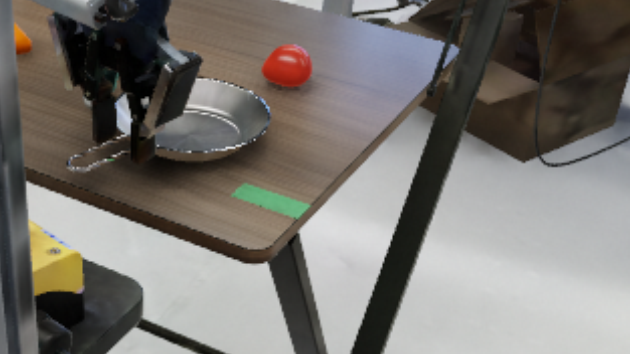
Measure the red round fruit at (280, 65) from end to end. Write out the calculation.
Actual size ≈ 4.5 cm
Endpoints: (263, 65), (311, 65)
Size in the image = 311 - 263 = 48 px
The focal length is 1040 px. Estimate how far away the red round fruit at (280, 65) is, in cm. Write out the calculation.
Depth = focal length · actual size / size in the image = 1040 · 4.5 / 48 = 97.5 cm
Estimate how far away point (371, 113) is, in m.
0.965
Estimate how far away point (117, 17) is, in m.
0.642
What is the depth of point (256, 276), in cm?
193.7
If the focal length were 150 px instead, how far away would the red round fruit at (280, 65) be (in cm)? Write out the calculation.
Depth = focal length · actual size / size in the image = 150 · 4.5 / 48 = 14.1 cm
